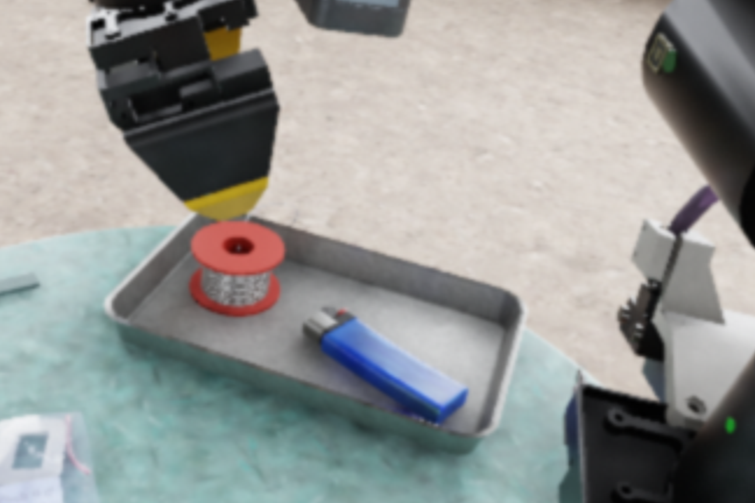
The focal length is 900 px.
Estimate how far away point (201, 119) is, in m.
0.34
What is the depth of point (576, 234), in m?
1.47
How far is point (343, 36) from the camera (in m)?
2.17
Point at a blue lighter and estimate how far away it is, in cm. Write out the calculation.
Pixel: (420, 392)
Endpoints: (309, 315), (456, 411)
Size in pixels = √((456 − 309)² + (411 − 315)²) = 176 px
Real size ≈ 8.1 cm
Distance = focal length × real size ÷ size in pixels = 900 × 8.1 ÷ 176 = 41.4 cm
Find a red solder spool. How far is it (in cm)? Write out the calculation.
Pixel: (248, 292)
Endpoints: (233, 316), (239, 221)
Size in pixels = √((239 − 233)² + (316 − 221)²) = 95 px
Real size ≈ 5.0 cm
Distance = focal length × real size ÷ size in pixels = 900 × 5.0 ÷ 95 = 47.4 cm
